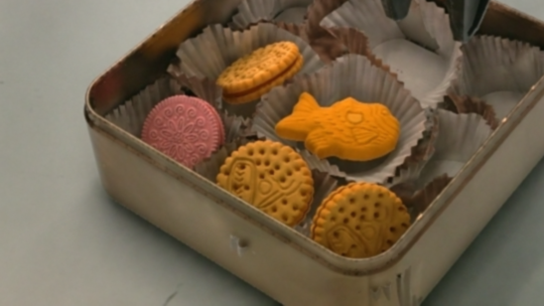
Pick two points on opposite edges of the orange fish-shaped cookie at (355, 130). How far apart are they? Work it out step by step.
True size ≈ 6.2 cm
Edge pixels: (279, 122), (398, 135)
Size in the image = sqrt((398 - 279)^2 + (135 - 122)^2) = 120 px
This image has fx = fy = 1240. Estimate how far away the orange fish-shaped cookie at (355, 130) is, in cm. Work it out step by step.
Distance from the camera = focal length * true size / size in the image = 1240 * 6.2 / 120 = 64.1 cm
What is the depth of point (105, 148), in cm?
60.2
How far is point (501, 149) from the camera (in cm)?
59.1
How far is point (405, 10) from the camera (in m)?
0.532
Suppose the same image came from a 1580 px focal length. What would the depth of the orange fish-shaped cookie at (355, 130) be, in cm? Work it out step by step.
Distance from the camera = focal length * true size / size in the image = 1580 * 6.2 / 120 = 81.6 cm
